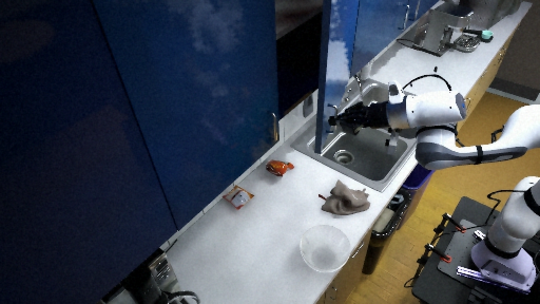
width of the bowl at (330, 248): 0.6 feet
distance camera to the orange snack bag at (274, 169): 6.0 feet
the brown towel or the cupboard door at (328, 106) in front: The cupboard door
